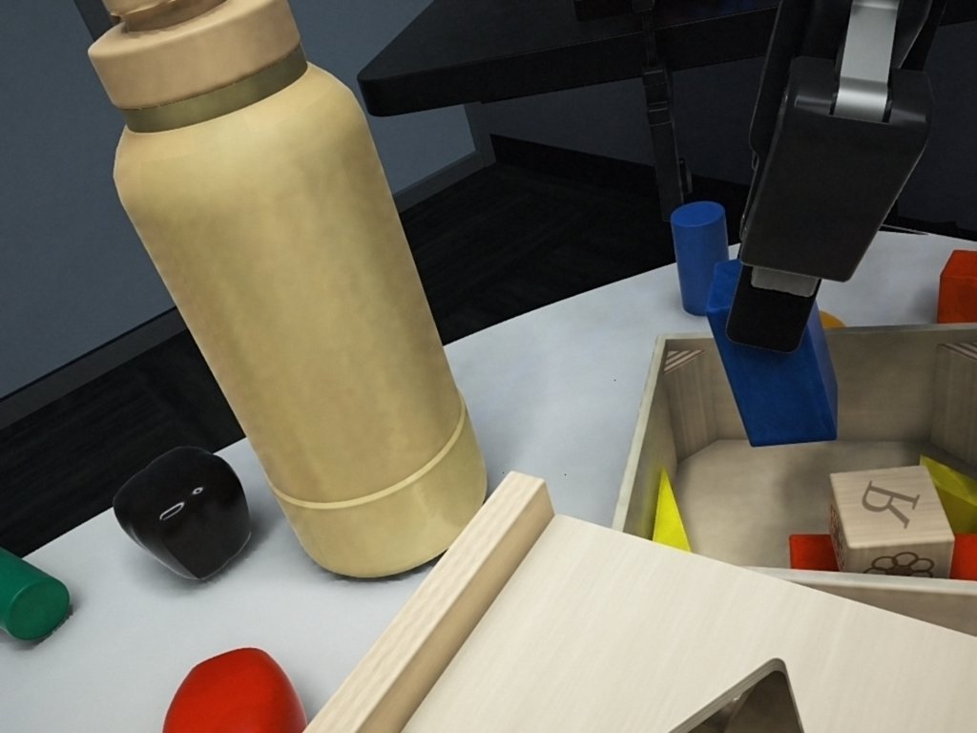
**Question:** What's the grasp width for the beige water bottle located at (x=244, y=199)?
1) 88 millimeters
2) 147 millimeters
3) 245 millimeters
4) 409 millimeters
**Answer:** 1

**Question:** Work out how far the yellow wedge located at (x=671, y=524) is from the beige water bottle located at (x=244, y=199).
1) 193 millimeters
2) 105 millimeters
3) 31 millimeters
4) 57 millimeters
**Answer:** 1

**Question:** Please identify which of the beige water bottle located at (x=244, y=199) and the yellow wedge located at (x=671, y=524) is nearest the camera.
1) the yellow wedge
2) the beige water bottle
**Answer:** 2

